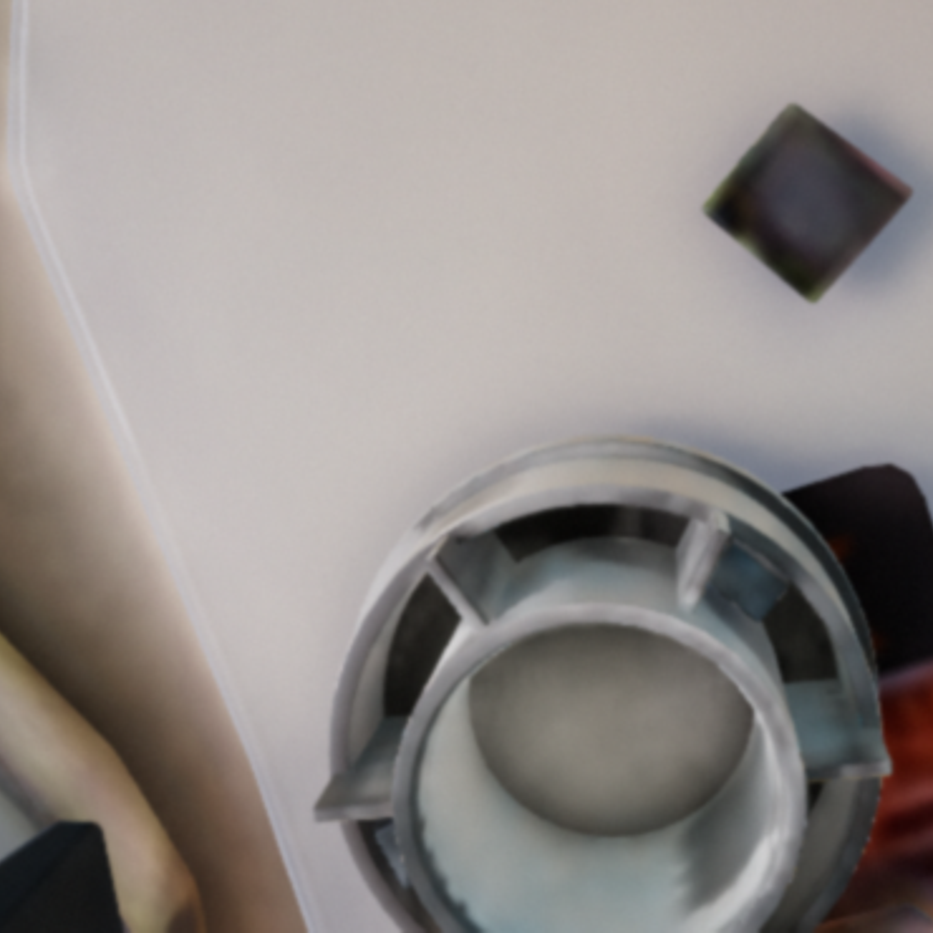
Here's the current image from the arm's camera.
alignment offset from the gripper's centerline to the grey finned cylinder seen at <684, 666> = Right: 0.5 cm; down: 1.1 cm
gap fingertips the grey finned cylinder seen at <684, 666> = 4.2 cm
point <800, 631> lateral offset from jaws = Right: 1.6 cm
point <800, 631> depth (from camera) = 14.5 cm
